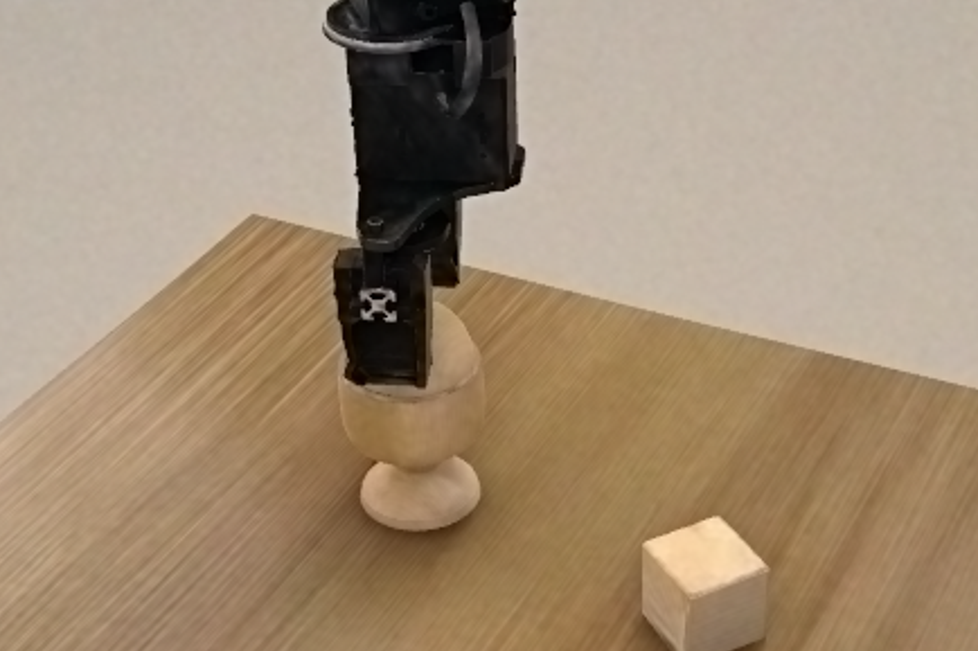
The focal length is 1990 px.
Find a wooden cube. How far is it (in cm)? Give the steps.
Location: (717, 607)
Edges: (682, 529), (728, 650)
Apparent size = √((728 - 682)² + (650 - 529)²) = 129 px
Actual size ≈ 4.1 cm
Depth = focal length × actual size / apparent size = 1990 × 4.1 / 129 = 63.2 cm
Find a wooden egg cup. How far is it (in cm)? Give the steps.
Location: (397, 489)
Edges: (354, 443), (479, 432)
Apparent size = √((479 - 354)² + (443 - 432)²) = 125 px
Actual size ≈ 4.2 cm
Depth = focal length × actual size / apparent size = 1990 × 4.2 / 125 = 66.9 cm
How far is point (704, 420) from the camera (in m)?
0.724
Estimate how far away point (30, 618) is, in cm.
64.6
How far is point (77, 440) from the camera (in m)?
0.724
